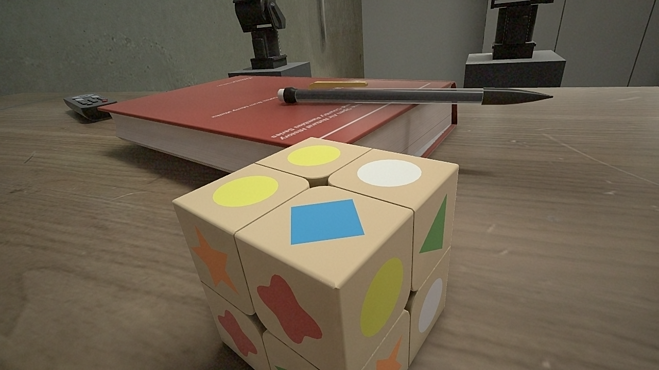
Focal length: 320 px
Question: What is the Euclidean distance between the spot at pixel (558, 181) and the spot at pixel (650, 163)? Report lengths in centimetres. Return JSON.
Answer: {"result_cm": 5.6}

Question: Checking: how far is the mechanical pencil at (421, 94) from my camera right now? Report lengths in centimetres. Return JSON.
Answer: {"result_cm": 17.4}

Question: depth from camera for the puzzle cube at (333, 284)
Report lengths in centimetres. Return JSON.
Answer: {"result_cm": 4.6}

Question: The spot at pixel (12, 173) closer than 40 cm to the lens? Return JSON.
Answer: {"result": true}

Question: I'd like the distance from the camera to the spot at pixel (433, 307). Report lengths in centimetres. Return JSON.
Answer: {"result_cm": 8.9}

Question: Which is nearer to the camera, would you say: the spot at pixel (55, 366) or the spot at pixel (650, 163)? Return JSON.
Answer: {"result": "spot at pixel (55, 366)"}

